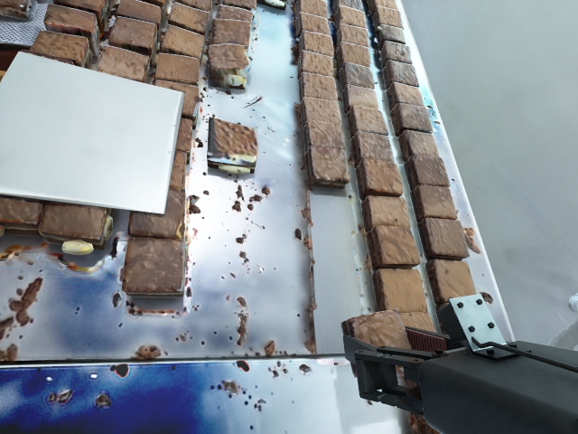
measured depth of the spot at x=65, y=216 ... 35.2 cm
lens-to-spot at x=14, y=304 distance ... 33.3 cm
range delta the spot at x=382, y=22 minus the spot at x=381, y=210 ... 23.5 cm
